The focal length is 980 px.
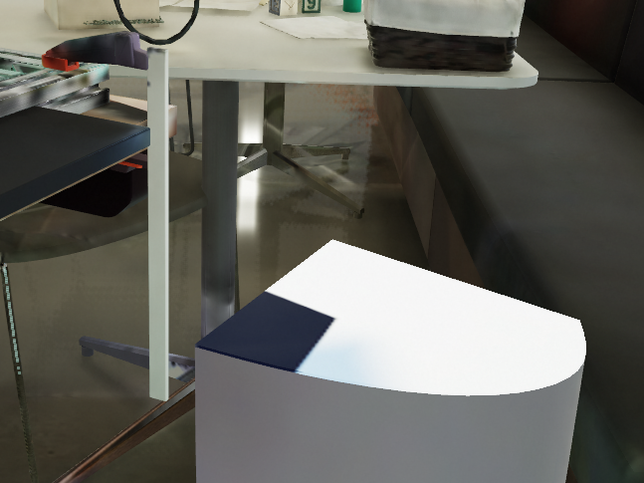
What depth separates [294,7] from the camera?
142.3 centimetres

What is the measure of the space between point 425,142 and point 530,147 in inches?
12.51

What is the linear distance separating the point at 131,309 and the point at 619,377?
52.05 inches

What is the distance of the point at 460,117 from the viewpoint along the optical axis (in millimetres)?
1938

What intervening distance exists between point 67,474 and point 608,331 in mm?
848

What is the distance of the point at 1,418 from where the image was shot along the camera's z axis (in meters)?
1.72

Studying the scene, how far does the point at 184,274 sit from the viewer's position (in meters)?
2.31

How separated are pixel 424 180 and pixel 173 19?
1.24m

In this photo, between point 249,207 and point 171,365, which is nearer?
point 171,365

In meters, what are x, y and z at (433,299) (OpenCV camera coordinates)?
(0.084, 0.043, 0.738)

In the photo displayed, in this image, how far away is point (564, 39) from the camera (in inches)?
104.33

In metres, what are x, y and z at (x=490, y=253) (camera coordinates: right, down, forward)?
(0.244, 0.017, 1.427)

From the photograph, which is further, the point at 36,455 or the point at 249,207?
the point at 249,207

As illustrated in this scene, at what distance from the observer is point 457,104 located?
6.639 feet

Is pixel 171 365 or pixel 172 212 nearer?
pixel 172 212

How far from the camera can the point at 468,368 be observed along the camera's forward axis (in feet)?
2.10

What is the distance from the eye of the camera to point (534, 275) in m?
1.26
